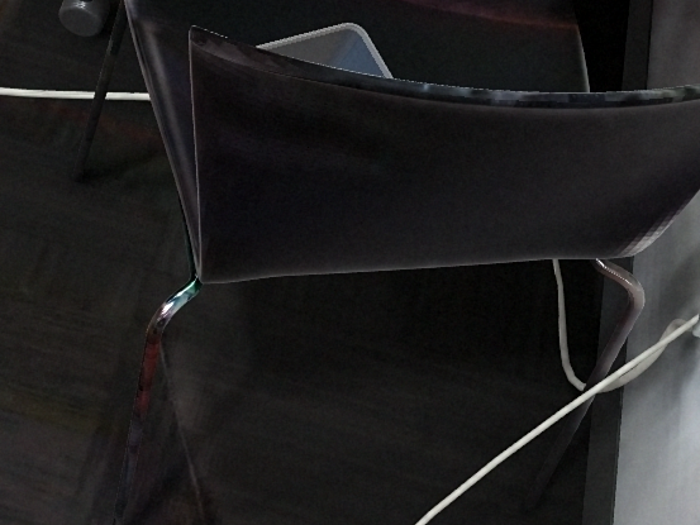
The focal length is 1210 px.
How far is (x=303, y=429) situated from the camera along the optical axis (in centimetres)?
149.5

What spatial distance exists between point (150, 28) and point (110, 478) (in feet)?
1.815

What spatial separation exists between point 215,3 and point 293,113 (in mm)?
451

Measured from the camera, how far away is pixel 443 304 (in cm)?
163.2

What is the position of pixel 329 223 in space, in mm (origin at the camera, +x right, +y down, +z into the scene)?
(-16, -30, 931)

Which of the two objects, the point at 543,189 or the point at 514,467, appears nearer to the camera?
the point at 543,189

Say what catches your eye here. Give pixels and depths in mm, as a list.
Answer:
- black chair (462, 33): 1264 mm

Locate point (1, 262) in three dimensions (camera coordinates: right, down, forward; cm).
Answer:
(-44.5, 0.0, 151.7)

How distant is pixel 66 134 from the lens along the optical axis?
64.44 inches

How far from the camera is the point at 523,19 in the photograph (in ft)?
4.170

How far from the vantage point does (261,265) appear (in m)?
0.986

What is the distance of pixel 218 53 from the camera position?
0.771 meters

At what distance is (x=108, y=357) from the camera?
4.871ft

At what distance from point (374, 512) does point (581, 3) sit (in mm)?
954

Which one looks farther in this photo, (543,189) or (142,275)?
(142,275)

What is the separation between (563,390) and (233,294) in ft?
1.475

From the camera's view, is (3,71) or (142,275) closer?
(142,275)

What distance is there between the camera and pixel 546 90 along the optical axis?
1.229m
